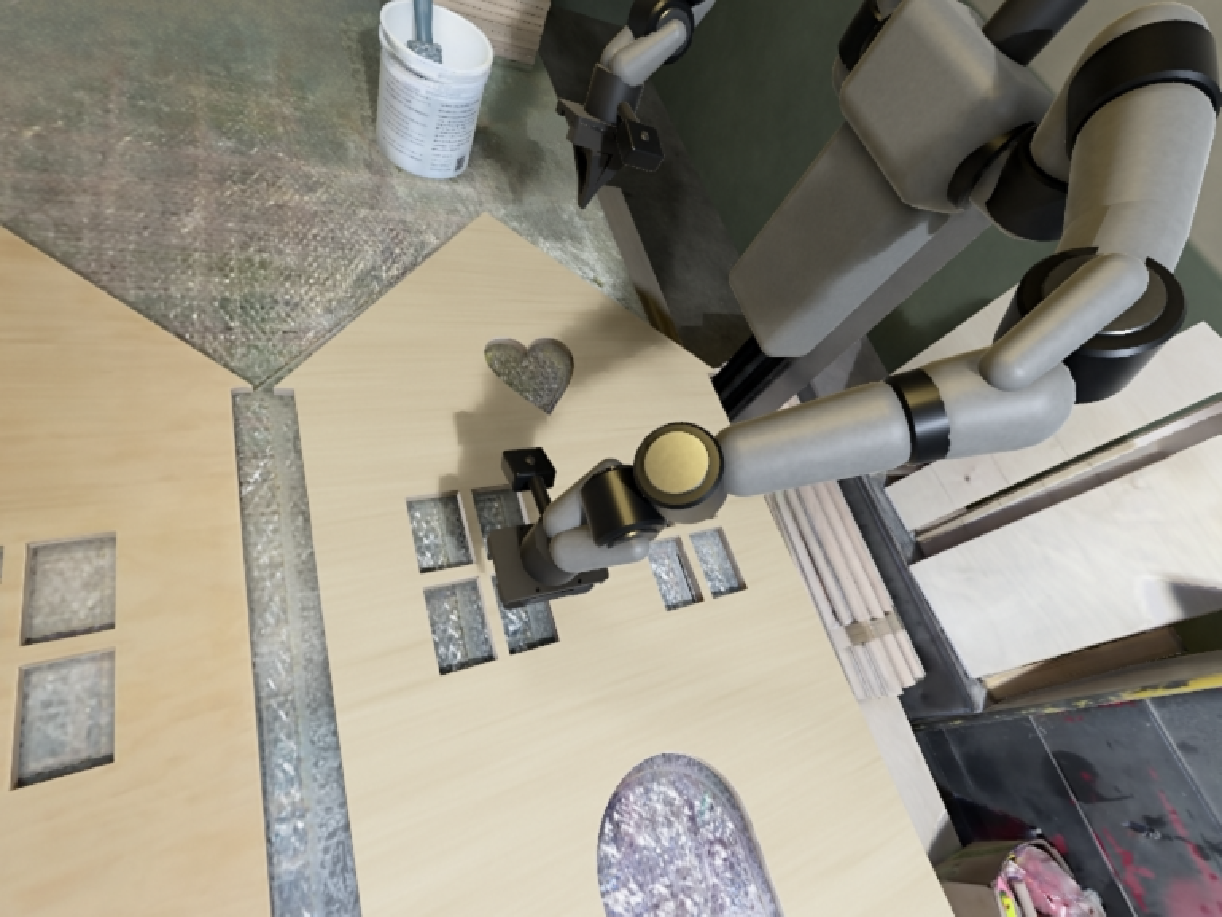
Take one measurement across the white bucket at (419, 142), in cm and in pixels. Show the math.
Actual span: about 15.3 cm
Edge pixels: (379, 87), (483, 91)
Span in pixels = sqrt((483 - 379)^2 + (91 - 87)^2) = 104 px
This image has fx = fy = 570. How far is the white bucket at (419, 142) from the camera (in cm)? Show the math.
Distance from the camera = focal length * actual span / span in pixels = 570 * 15.3 / 104 = 83.9 cm
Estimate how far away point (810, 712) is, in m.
0.733
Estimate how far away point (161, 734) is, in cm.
47.9
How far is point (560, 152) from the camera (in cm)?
112.2
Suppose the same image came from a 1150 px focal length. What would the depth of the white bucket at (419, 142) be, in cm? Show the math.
Distance from the camera = focal length * actual span / span in pixels = 1150 * 15.3 / 104 = 169.2 cm
